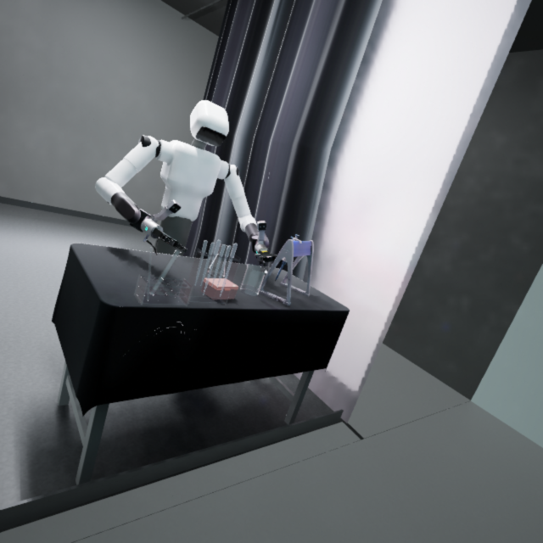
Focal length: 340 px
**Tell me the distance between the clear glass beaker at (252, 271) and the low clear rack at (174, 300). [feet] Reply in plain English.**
The straight-line distance between the clear glass beaker at (252, 271) and the low clear rack at (174, 300) is 1.3 ft.

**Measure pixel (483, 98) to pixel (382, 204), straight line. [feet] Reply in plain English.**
The 3D distance between pixel (483, 98) and pixel (382, 204) comes to 2.3 ft.

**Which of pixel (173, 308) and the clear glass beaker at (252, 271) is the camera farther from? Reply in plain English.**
When pixel (173, 308) and the clear glass beaker at (252, 271) are compared by camera distance, the farther is the clear glass beaker at (252, 271).

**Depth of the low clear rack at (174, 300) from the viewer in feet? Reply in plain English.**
The low clear rack at (174, 300) is at a depth of 3.7 ft.

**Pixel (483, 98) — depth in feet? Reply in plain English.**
The range from the camera to pixel (483, 98) is 5.5 ft.

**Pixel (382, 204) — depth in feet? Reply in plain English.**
The camera is separated from pixel (382, 204) by 6.7 ft.

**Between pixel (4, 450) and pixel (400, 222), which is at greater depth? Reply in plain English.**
Between pixel (400, 222) and pixel (4, 450), the one that lies farther from the camera is pixel (400, 222).

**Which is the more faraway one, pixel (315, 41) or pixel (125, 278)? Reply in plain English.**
From the camera's viewpoint, the farther of pixel (315, 41) and pixel (125, 278) is pixel (315, 41).

